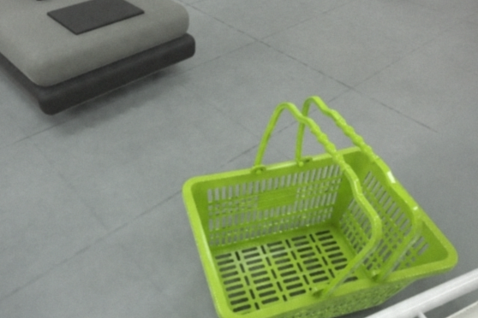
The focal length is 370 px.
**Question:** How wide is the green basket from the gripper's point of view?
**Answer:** 25.9 centimeters

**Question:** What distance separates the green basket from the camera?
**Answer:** 48.0 centimeters

